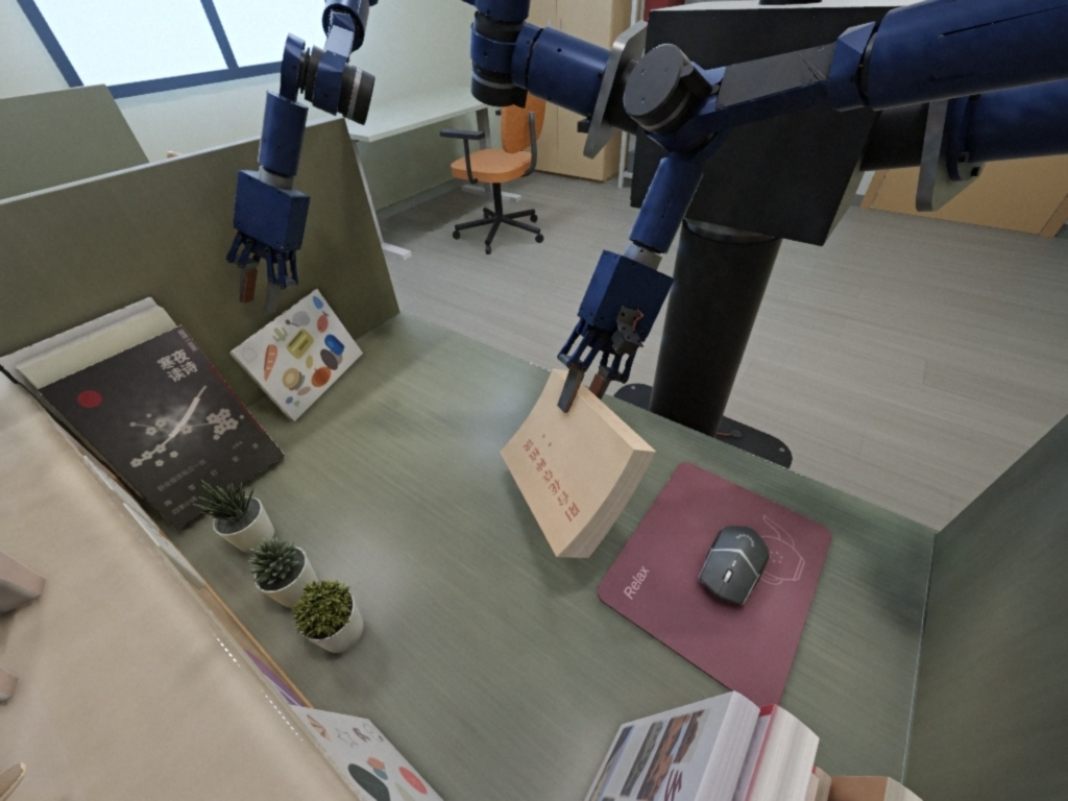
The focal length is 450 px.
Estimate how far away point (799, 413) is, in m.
1.759
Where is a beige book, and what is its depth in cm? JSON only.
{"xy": [567, 463], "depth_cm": 53.3}
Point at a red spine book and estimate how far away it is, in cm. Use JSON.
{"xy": [780, 763], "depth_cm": 23.9}
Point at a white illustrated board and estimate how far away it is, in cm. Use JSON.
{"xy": [307, 353], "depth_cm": 82.3}
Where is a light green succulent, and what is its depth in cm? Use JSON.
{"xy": [321, 612], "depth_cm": 46.6}
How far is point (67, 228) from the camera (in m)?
0.559
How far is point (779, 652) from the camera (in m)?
0.489
